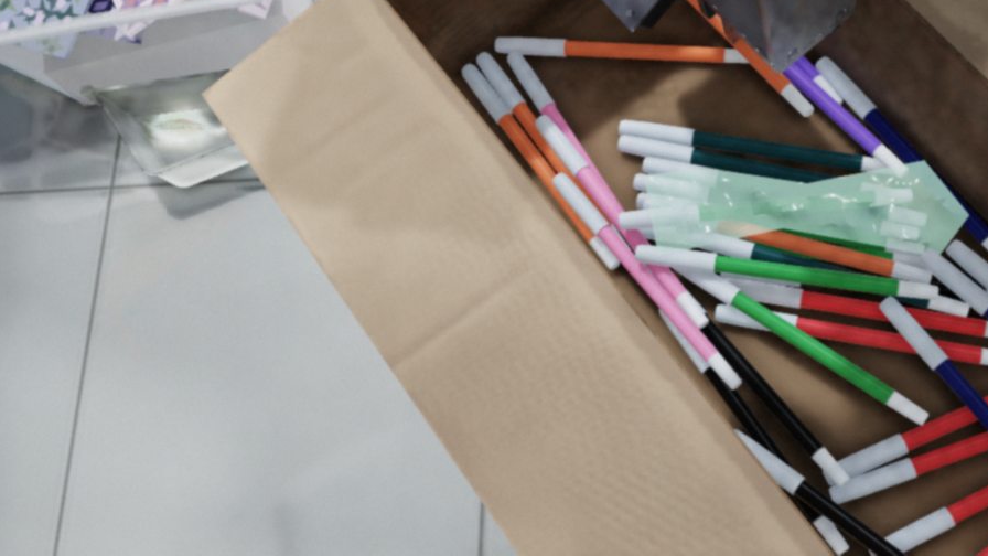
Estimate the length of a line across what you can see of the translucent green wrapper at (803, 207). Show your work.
Actual size ≈ 15.3 cm
Opposite edges: (649, 208), (962, 207)
Size in the image = √((962 − 649)² + (208 − 207)²) = 313 px
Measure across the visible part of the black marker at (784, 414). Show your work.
Actual size ≈ 10.1 cm
Opposite edges: (706, 325), (845, 484)
Size in the image = √((845 − 706)² + (484 − 325)²) = 211 px
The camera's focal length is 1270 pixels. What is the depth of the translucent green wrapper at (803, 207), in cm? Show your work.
Depth = focal length × actual size ÷ size in the image = 1270 × 15.3 ÷ 313 = 62.1 cm
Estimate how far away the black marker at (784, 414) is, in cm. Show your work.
Depth = focal length × actual size ÷ size in the image = 1270 × 10.1 ÷ 211 = 60.8 cm
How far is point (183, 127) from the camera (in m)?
1.31
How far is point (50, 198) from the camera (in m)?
1.31
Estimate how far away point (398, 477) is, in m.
1.14
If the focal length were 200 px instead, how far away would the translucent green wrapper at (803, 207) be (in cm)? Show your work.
Depth = focal length × actual size ÷ size in the image = 200 × 15.3 ÷ 313 = 9.8 cm
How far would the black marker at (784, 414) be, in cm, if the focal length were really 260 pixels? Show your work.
Depth = focal length × actual size ÷ size in the image = 260 × 10.1 ÷ 211 = 12.4 cm
